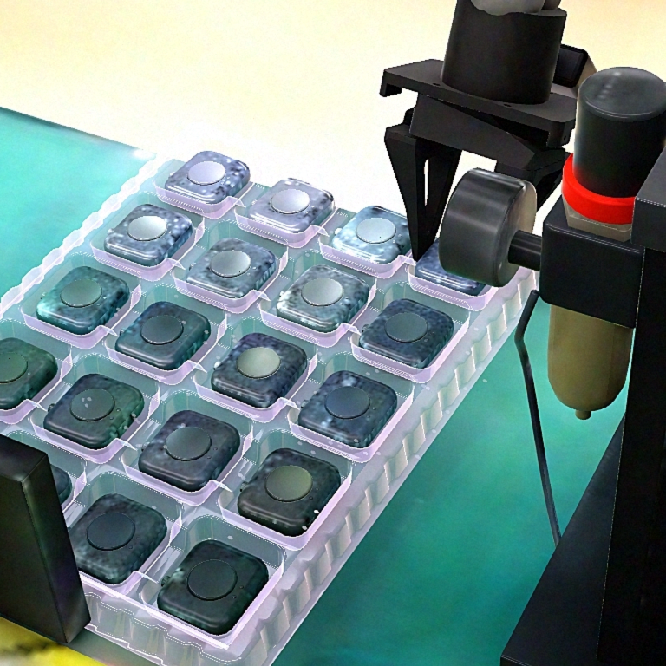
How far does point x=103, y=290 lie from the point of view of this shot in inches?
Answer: Its depth is about 32.4 inches.
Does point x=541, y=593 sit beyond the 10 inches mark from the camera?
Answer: yes
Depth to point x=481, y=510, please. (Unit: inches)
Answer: Somewhere near 28.2 inches.
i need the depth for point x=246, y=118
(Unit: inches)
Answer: Point x=246, y=118 sits about 87.6 inches away.
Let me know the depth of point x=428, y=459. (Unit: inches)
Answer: Somewhere near 29.2 inches.
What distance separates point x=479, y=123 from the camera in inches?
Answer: 30.2 inches or so.
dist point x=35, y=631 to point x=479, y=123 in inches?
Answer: The distance is about 12.9 inches.
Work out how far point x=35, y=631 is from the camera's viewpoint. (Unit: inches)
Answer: Somewhere near 26.7 inches.
